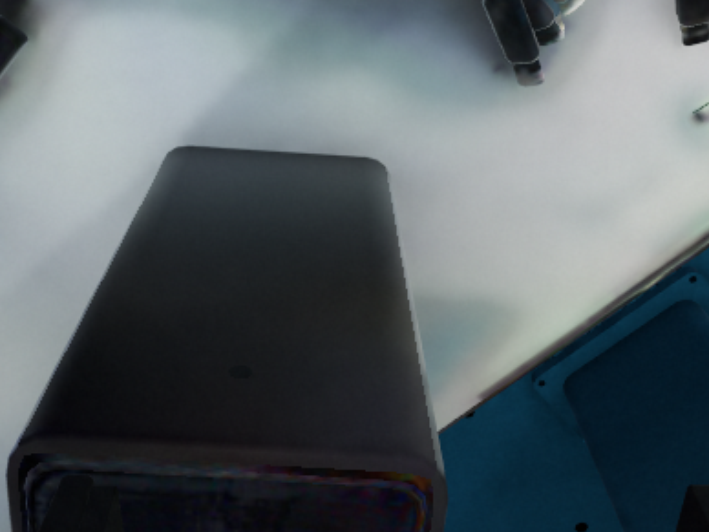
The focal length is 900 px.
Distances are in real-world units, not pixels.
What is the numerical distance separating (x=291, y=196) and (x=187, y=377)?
0.09 meters

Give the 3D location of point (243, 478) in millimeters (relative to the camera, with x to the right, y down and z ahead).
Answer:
(-17, 32, 137)

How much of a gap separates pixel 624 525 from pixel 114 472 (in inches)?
23.76

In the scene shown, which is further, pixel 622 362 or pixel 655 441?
pixel 622 362

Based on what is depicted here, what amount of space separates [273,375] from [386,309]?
0.03 meters

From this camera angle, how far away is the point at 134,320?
0.552 ft

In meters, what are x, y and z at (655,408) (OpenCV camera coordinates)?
(0.238, 0.113, 0.727)

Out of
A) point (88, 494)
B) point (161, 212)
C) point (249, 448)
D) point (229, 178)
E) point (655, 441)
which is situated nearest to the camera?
point (88, 494)

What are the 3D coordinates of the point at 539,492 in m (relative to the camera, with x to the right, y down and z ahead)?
(0.183, 0.224, 0.905)

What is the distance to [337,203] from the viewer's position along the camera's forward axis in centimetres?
23.0

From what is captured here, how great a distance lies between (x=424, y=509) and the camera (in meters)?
0.14

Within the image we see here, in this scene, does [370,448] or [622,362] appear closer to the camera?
[370,448]

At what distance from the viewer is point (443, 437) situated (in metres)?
0.87

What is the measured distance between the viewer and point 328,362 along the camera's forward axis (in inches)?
6.33

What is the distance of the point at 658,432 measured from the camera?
0.71 m

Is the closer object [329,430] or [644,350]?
[329,430]

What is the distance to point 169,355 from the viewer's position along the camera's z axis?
0.16 m

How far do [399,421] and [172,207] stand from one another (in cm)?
9.7

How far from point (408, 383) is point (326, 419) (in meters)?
0.02

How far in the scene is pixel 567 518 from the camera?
920 mm

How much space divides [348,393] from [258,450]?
0.02 metres

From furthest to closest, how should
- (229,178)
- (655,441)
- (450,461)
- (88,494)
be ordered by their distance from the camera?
1. (450,461)
2. (655,441)
3. (229,178)
4. (88,494)

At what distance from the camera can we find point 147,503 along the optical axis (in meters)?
0.14
